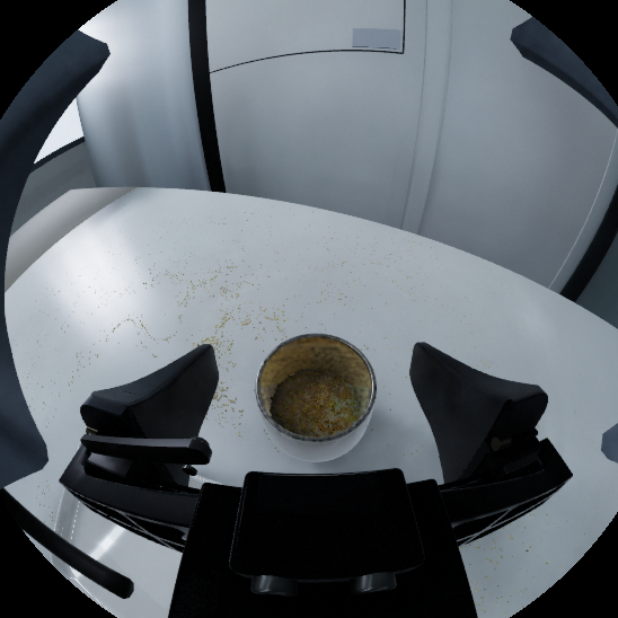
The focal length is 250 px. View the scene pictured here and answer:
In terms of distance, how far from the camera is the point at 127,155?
45.88 inches

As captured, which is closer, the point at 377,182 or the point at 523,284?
the point at 523,284

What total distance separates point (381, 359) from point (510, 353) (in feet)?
0.527

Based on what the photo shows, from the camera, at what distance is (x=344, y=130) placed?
0.658 m

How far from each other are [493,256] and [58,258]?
4.286 ft

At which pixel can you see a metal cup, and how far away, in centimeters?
(338,363), 17.1 centimeters

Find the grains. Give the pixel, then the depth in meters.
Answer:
[310,405], 0.160 meters

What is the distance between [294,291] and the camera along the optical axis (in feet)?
0.958

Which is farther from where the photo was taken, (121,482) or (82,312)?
(82,312)

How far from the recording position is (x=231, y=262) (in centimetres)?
33.5

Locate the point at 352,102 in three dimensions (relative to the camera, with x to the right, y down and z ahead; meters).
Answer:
(0.129, -0.630, 0.578)

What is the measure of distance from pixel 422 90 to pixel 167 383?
82.5cm

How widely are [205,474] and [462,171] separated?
0.866 meters

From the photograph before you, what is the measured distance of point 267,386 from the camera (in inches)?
6.05

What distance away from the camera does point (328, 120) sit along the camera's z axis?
0.653m

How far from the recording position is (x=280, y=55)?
20.74 inches

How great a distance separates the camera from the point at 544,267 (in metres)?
0.593

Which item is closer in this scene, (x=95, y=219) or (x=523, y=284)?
(x=523, y=284)

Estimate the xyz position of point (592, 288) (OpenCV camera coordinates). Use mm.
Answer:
(1037, -77, 493)
